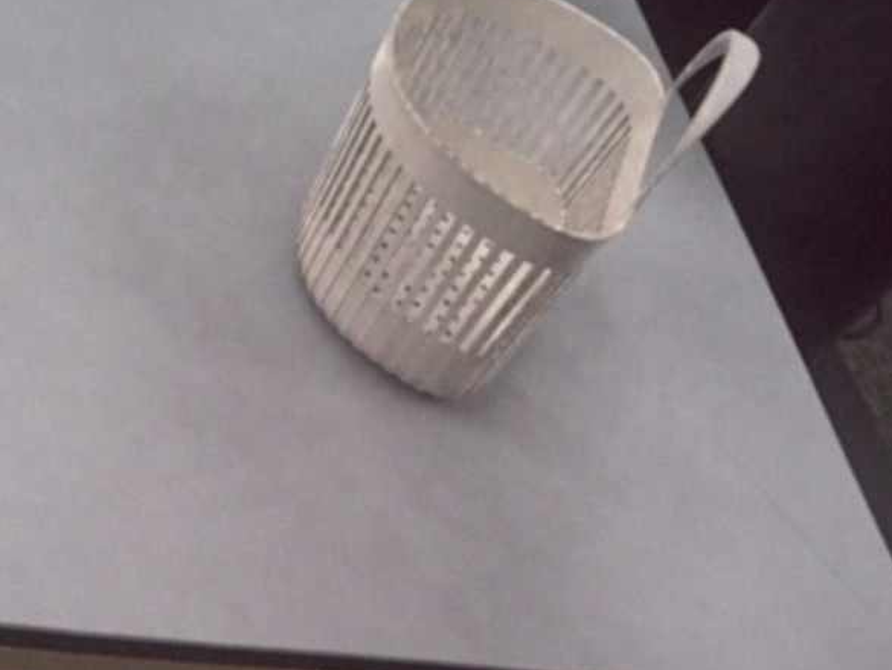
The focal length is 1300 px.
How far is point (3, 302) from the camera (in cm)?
46.4
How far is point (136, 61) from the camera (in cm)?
58.2
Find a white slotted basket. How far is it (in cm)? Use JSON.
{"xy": [532, 237], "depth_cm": 45.0}
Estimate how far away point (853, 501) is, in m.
0.599
